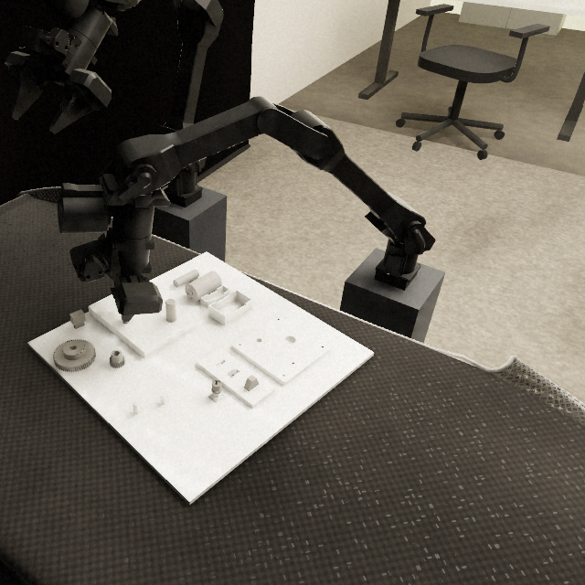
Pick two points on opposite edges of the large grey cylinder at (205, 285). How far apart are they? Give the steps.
Real size ≈ 6.5 cm
Opposite edges: (187, 295), (220, 277)
Size in the image = √((220 - 187)² + (295 - 277)²) = 38 px
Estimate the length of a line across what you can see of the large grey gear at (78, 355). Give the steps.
Real size ≈ 6.4 cm
Opposite edges: (53, 355), (95, 355)
Size in the image = 95 - 53 = 42 px
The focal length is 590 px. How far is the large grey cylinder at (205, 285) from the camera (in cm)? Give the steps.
Depth = focal length × real size / size in the image = 590 × 6.5 / 38 = 100.9 cm
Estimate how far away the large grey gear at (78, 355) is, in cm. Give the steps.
Depth = focal length × real size / size in the image = 590 × 6.4 / 42 = 89.9 cm
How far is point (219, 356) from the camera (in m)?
0.891
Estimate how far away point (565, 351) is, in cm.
210.6
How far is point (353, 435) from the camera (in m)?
0.792
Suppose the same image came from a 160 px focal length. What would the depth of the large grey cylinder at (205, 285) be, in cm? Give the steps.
Depth = focal length × real size / size in the image = 160 × 6.5 / 38 = 27.4 cm
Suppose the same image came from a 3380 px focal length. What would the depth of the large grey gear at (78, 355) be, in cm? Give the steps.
Depth = focal length × real size / size in the image = 3380 × 6.4 / 42 = 515.0 cm
